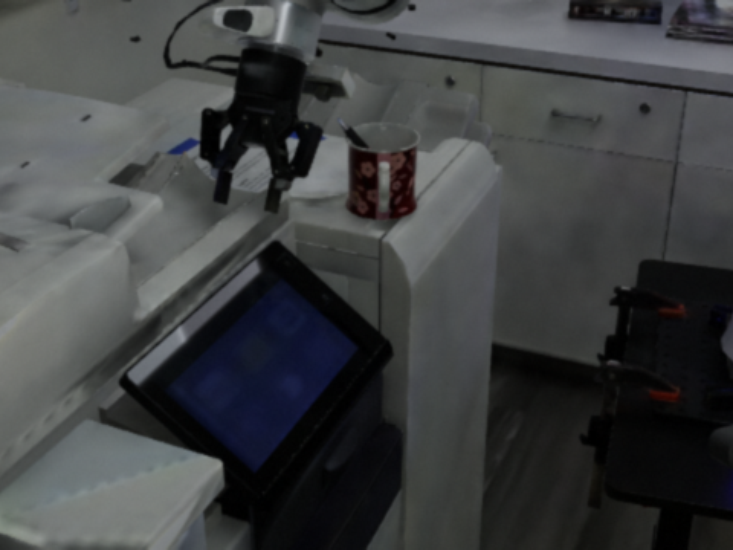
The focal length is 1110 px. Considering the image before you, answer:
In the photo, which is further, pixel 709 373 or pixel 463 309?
pixel 463 309

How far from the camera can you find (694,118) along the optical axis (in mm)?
2322

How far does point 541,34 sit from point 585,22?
151 mm

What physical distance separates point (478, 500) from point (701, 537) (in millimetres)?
630

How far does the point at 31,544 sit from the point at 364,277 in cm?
59.4

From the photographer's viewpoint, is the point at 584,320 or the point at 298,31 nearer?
the point at 298,31

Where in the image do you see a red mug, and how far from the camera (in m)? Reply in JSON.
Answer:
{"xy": [393, 197], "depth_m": 1.359}

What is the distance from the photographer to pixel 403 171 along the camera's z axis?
1.348 metres

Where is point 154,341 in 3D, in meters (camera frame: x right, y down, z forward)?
(-0.209, 0.066, 1.102)

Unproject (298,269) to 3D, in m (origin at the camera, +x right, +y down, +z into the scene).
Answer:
(-0.073, -0.006, 1.190)

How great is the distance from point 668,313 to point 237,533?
835 millimetres

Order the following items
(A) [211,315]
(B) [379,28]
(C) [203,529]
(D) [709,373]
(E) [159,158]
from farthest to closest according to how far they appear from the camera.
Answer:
(B) [379,28]
(D) [709,373]
(E) [159,158]
(A) [211,315]
(C) [203,529]

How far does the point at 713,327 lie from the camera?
158.9cm

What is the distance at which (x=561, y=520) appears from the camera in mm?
2354

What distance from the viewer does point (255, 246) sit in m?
1.268

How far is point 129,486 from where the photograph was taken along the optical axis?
0.930 m

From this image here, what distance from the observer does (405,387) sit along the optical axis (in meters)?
1.416

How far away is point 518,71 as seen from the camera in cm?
243.4

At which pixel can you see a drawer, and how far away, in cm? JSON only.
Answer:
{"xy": [620, 122], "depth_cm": 239.2}
